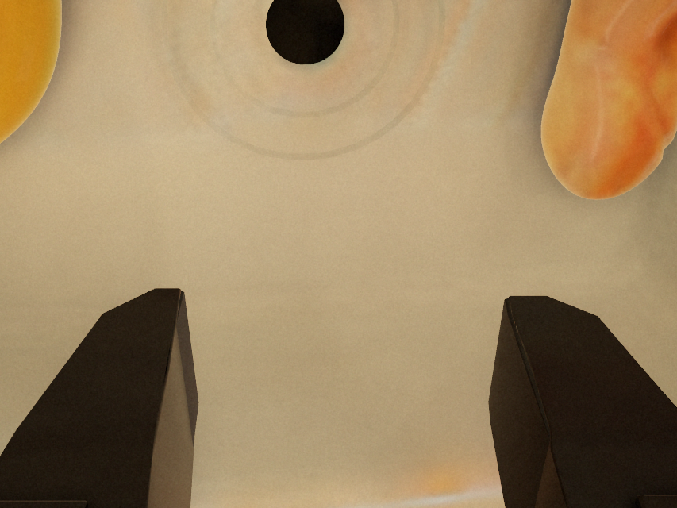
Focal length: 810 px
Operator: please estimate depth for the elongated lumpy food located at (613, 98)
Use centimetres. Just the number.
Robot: 16.7
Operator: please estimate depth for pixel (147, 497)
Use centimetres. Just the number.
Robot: 7.5
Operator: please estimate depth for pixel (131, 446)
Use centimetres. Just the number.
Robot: 8.0
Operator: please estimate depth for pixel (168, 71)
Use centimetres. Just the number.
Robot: 17.4
